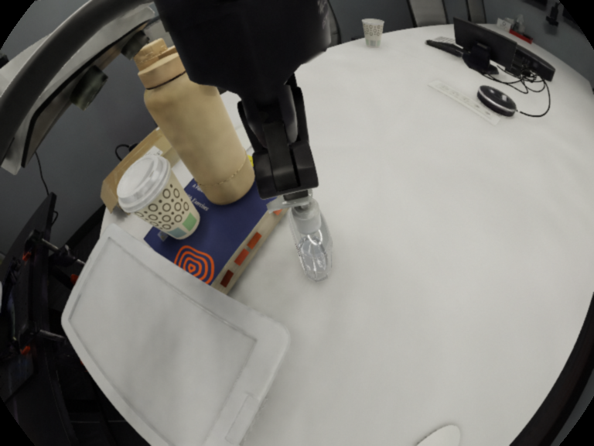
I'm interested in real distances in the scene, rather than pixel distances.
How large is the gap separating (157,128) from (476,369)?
835 mm

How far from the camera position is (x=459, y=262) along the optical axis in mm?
302

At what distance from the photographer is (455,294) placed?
0.921 feet

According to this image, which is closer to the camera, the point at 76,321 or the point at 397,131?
the point at 76,321

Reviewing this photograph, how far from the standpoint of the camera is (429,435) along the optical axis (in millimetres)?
184

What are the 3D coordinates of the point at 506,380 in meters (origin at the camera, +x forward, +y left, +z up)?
(0.193, -0.307, -0.231)

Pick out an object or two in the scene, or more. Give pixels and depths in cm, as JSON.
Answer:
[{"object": "tan water bottle", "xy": [204, 115], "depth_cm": 24.1}, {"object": "black touch screen", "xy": [465, 34], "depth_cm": 53.8}, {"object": "paper cup", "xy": [172, 219], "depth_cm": 30.1}, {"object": "clear pump bottle", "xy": [316, 255], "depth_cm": 24.3}, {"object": "white cup lid", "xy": [151, 169], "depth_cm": 25.3}, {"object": "white storage box lid", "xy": [209, 349], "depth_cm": 19.3}]

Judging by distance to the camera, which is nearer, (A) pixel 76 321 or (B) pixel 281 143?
(B) pixel 281 143

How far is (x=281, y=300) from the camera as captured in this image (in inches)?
12.79

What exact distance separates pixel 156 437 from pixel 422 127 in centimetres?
68.9

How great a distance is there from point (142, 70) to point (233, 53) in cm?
21.2

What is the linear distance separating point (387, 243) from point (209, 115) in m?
0.303

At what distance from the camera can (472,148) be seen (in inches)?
16.02

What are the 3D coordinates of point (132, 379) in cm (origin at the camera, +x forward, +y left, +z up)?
(18.0, 18.5, -17.5)

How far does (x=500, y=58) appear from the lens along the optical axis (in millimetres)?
514

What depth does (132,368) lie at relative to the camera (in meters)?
0.187

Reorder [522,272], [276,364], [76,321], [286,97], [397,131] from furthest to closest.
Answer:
[397,131] > [522,272] > [76,321] > [276,364] > [286,97]

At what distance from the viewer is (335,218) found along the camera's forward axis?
0.377 m
